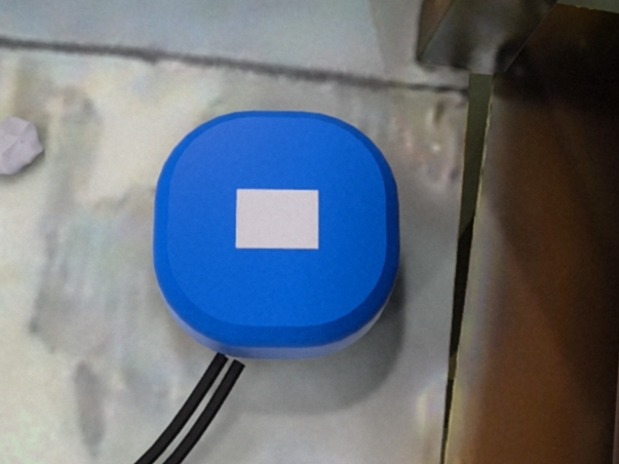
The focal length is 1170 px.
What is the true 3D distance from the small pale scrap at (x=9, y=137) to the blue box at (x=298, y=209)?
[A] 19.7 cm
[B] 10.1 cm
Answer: [B] 10.1 cm
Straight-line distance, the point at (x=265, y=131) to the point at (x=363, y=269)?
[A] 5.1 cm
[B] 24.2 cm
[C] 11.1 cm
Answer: [A] 5.1 cm
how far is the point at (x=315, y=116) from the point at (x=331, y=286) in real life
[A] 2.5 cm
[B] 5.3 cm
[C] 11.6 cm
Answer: [B] 5.3 cm
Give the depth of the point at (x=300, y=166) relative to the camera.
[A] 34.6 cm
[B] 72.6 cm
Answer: [A] 34.6 cm
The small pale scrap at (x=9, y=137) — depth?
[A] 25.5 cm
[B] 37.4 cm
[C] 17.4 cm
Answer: [B] 37.4 cm
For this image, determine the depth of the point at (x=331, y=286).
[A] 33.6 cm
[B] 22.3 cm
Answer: [A] 33.6 cm
